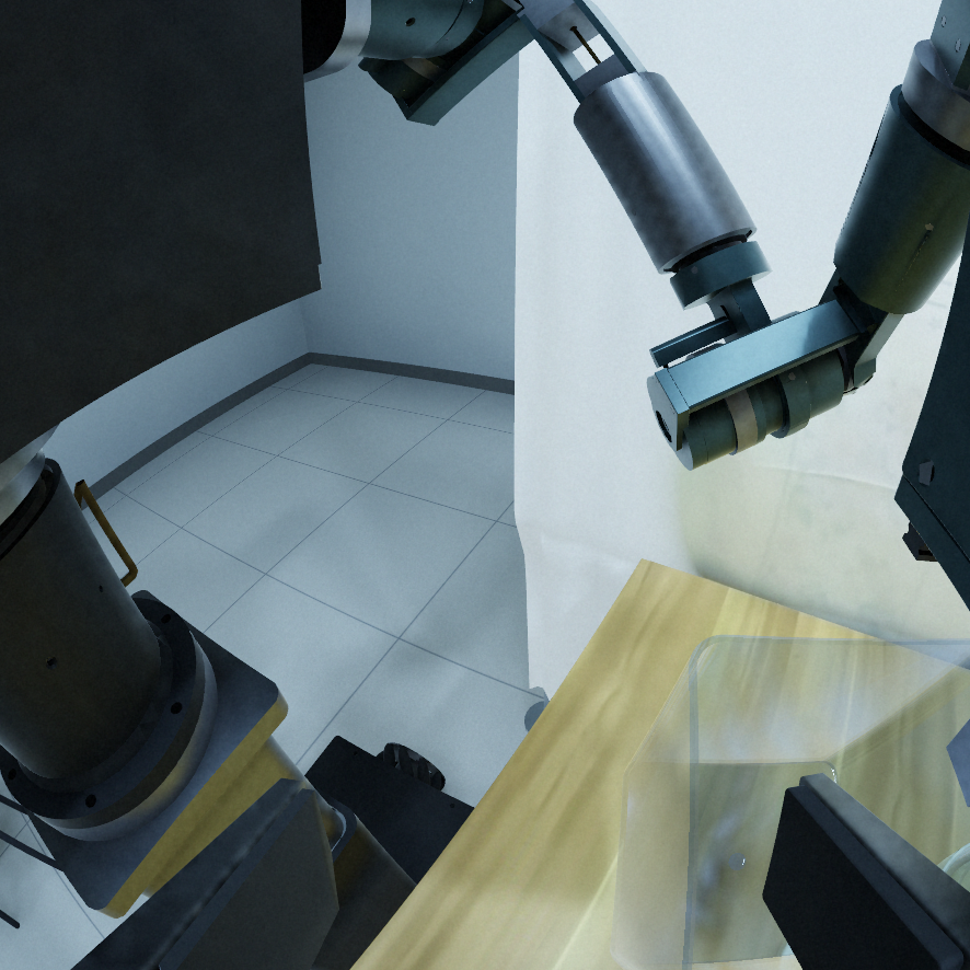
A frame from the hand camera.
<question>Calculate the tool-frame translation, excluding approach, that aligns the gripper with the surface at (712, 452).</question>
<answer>Right 9.2 centimetres, up 8.1 centimetres</answer>
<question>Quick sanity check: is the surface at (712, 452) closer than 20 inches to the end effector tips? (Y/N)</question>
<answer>Y</answer>
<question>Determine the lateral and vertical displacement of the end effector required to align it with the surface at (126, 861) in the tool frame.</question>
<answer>Left 17.8 centimetres, down 9.7 centimetres</answer>
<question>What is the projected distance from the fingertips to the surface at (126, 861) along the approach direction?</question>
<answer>Approx. 7.6 centimetres</answer>
